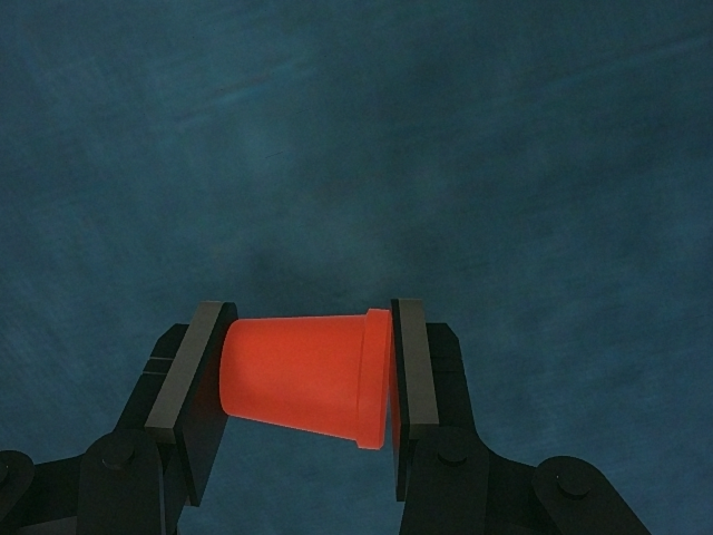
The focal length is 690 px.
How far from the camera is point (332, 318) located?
0.144 m

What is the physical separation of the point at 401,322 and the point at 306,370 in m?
0.021

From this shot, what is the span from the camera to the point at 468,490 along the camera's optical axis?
4.15 inches

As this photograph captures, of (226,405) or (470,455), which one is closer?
(470,455)

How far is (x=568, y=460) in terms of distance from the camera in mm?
110

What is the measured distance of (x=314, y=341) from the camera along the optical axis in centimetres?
13.7

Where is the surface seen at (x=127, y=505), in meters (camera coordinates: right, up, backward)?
(-0.034, -0.036, -0.103)

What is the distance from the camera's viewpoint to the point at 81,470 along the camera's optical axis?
10.8cm

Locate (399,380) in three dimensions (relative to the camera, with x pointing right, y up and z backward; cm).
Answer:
(0.8, -2.1, -12.6)

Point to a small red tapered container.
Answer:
[284, 367]

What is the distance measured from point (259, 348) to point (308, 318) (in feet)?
0.043

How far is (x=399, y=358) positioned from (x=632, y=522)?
48 millimetres

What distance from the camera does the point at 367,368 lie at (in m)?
0.132

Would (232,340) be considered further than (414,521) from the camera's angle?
Yes

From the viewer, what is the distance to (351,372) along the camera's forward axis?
0.437ft

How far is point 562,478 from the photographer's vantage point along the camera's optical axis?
10.5cm

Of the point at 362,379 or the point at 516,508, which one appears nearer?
the point at 516,508
